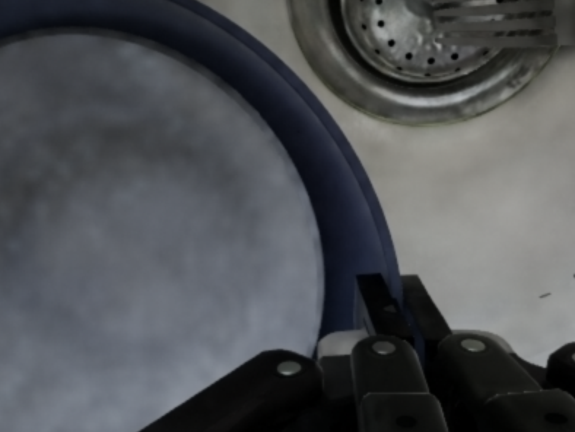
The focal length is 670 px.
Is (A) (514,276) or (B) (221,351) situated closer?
(B) (221,351)

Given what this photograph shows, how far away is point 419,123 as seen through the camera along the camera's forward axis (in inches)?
11.20

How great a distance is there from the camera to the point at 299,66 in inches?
11.25

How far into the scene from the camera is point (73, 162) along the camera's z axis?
0.22 metres

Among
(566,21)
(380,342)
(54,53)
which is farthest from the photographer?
(566,21)

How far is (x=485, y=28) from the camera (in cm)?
26.4

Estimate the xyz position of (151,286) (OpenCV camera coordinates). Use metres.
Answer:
(-0.046, 0.024, 0.222)

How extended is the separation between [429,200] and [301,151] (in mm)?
107

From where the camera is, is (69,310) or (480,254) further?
(480,254)

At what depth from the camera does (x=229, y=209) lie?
0.21 m

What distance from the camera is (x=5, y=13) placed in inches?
6.83

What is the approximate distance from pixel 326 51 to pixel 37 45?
0.13 metres

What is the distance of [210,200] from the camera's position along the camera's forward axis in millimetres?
213

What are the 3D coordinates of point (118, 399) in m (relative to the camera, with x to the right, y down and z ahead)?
(-0.057, 0.062, 0.222)

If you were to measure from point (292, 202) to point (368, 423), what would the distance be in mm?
96

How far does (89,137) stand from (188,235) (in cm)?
4.4

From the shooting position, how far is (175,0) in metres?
0.14
